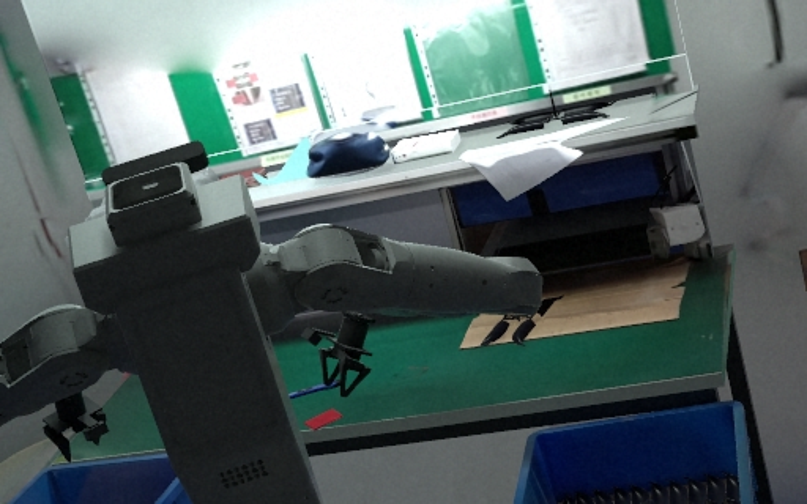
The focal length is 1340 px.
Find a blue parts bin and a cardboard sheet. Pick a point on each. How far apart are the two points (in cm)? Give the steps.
Blue parts bin: pixel (664, 444), depth ~ 258.2 cm
Cardboard sheet: pixel (572, 314), depth ~ 297.6 cm
Difference in the image plane ~ 26.5 cm
Depth difference = 297.6 - 258.2 = 39.4 cm
Distance = sqrt(difference in the image plane**2 + depth difference**2) = sqrt(26.5**2 + 39.4**2) = 47.5 cm
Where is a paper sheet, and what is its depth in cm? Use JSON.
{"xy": [544, 161], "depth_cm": 283.9}
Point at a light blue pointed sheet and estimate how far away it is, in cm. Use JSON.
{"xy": [297, 161], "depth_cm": 317.5}
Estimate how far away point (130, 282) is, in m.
1.90
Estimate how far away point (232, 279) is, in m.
1.91
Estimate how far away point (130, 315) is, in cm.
190.4
